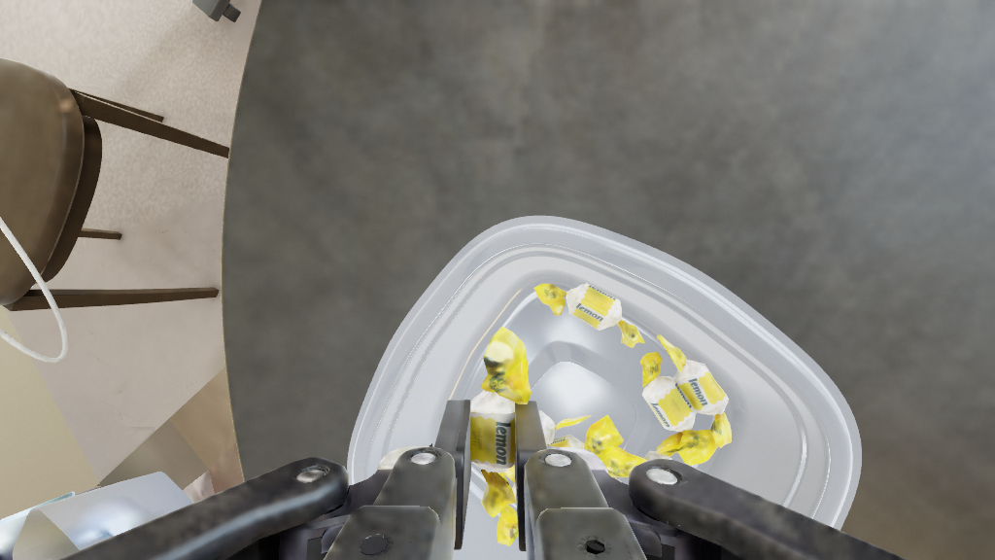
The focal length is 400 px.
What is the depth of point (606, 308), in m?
0.187
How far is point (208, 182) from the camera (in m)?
1.191
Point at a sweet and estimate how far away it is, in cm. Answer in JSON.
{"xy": [486, 451], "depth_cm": 11.4}
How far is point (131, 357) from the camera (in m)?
1.284
